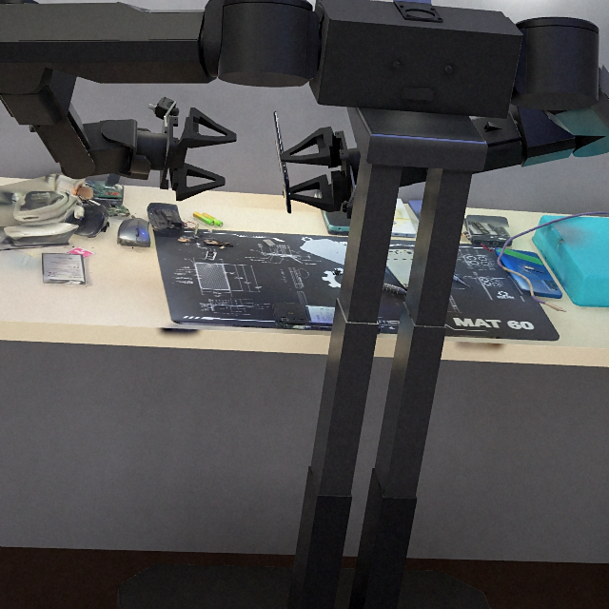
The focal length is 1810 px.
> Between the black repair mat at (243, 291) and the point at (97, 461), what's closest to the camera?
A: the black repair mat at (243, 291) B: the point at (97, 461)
A
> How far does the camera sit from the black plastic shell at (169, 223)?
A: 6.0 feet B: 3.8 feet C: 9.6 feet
C
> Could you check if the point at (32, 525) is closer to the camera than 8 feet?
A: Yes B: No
B
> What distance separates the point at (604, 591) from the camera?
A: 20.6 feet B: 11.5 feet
B
